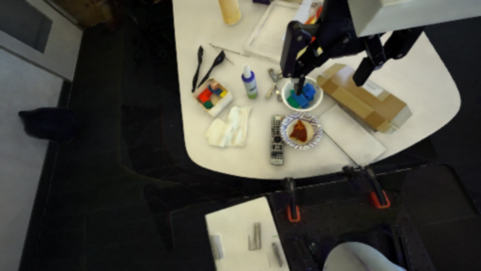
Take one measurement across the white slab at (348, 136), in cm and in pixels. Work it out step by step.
Physical size ~ 11.7 cm
Edge pixels: (339, 146), (360, 125)
Apparent size = sqrt((360 - 339)**2 + (146 - 125)**2) = 30 px
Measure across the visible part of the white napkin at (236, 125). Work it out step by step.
Physical size ~ 17.4 cm
Edge pixels: (233, 145), (240, 108)
Apparent size = sqrt((240 - 233)**2 + (145 - 108)**2) = 38 px
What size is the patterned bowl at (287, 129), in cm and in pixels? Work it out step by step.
Physical size ~ 15.2 cm
Edge pixels: (286, 116), (315, 144)
Apparent size = sqrt((315 - 286)**2 + (144 - 116)**2) = 40 px
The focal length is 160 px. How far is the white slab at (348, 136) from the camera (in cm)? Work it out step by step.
Distance from the camera = focal length * physical size / apparent size = 160 * 11.7 / 30 = 62.4 cm
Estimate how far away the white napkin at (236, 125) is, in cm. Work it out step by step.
Distance from the camera = focal length * physical size / apparent size = 160 * 17.4 / 38 = 73.3 cm
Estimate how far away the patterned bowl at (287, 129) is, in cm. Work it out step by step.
Distance from the camera = focal length * physical size / apparent size = 160 * 15.2 / 40 = 60.8 cm
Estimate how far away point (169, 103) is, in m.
1.755
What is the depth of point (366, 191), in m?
0.422
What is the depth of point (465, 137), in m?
1.137
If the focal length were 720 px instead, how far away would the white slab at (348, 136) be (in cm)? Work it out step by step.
Distance from the camera = focal length * physical size / apparent size = 720 * 11.7 / 30 = 280.8 cm
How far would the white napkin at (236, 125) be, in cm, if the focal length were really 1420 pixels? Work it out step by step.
Distance from the camera = focal length * physical size / apparent size = 1420 * 17.4 / 38 = 650.2 cm
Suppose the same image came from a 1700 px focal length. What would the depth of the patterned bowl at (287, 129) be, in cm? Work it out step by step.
Distance from the camera = focal length * physical size / apparent size = 1700 * 15.2 / 40 = 646.0 cm
